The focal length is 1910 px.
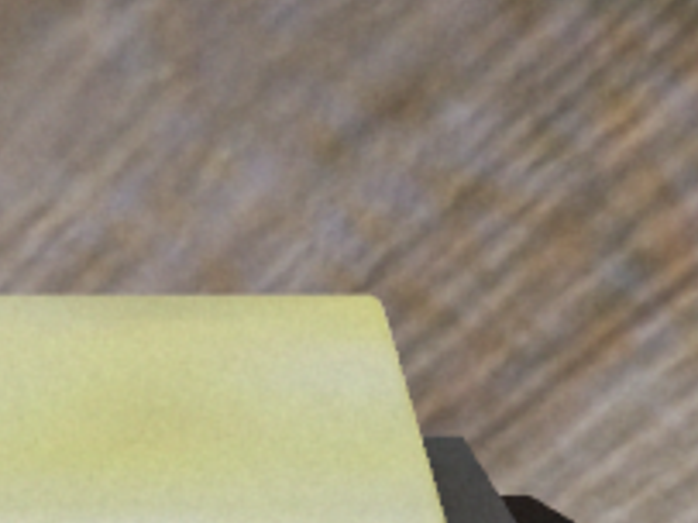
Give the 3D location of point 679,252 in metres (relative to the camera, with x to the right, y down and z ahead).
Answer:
(0.035, -0.001, 0.211)

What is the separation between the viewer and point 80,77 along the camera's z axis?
19.0 centimetres

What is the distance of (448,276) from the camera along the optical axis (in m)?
0.209

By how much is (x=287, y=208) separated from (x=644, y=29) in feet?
0.132

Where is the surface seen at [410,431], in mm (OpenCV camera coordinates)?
(4, 12, 138)

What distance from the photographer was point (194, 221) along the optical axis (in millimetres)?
201

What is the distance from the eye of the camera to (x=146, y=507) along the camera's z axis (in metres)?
0.128

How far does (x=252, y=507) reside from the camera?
0.129 metres

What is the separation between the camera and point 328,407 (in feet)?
0.457

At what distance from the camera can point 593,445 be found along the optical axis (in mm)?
225

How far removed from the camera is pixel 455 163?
0.201m

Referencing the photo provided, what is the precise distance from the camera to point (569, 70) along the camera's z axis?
0.197 metres

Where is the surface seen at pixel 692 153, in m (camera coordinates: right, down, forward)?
(0.035, -0.011, 0.204)
